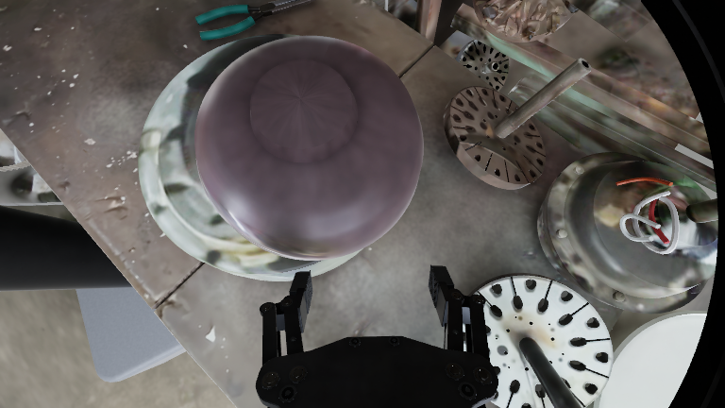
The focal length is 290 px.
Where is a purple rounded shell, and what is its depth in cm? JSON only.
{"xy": [288, 127], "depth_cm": 17.5}
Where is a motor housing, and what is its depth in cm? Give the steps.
Position in the image: (606, 224)
Edge pixels: (606, 304), (653, 162)
Size in pixels = sqrt((653 - 606)**2 + (304 - 162)**2) = 150 px
Actual size ~ 14.4 cm
Distance from the camera = focal length * actual size / size in pixels = 290 * 14.4 / 150 = 27.8 cm
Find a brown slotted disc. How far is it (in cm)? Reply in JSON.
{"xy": [513, 159], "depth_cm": 32.6}
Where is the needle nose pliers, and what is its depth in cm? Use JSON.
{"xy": [289, 5], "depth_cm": 41.9}
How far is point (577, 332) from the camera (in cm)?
26.7
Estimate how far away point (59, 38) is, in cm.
41.0
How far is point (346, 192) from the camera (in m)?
0.187
